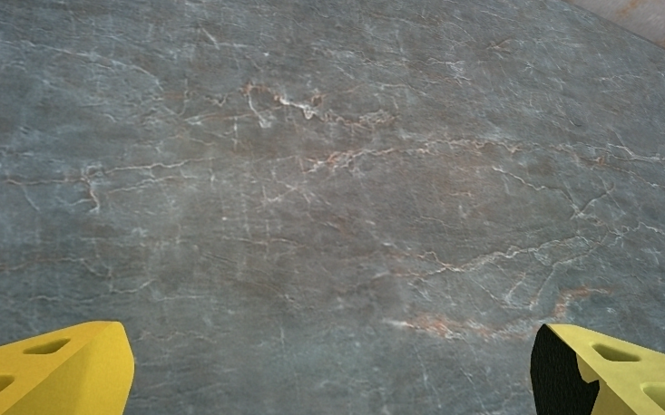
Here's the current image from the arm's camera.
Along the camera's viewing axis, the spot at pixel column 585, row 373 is 7.7 cm out.
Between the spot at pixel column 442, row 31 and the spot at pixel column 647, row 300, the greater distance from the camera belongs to the spot at pixel column 442, row 31.
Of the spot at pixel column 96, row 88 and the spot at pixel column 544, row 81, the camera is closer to the spot at pixel column 96, row 88.
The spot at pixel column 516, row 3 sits 38.4 cm from the camera.
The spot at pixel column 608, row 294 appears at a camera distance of 27.1 cm.
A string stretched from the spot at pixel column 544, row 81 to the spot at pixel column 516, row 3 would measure 7.8 cm.
